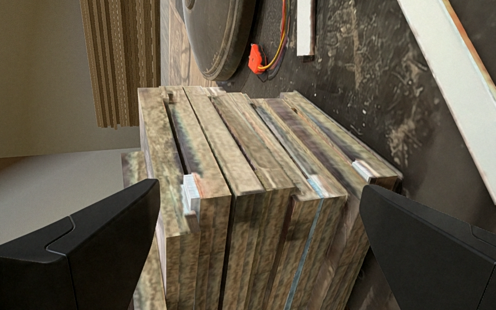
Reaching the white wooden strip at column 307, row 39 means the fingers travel 0.073 m right, 0.035 m up and 0.290 m forward.
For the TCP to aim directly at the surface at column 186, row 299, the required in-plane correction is 0.046 m left and 0.135 m down.
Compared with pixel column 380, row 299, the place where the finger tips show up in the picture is higher.
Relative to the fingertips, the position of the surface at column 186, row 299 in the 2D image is lower.
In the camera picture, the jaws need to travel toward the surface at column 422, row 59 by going up.
